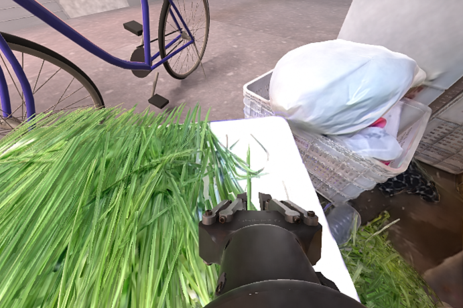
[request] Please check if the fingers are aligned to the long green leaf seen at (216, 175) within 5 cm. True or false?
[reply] False
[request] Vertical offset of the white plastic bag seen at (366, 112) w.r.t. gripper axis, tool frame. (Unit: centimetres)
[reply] up by 15.3
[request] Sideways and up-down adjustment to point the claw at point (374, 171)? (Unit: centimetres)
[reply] right by 36.0 / up by 0.7
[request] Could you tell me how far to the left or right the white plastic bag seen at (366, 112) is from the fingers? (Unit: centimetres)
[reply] right by 26.8
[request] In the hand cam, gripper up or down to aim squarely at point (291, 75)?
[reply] up
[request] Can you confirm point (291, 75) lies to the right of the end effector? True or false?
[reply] True
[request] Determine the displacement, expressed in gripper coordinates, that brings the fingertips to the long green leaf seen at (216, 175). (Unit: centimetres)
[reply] left by 6.7 / up by 1.8 / forward by 6.1
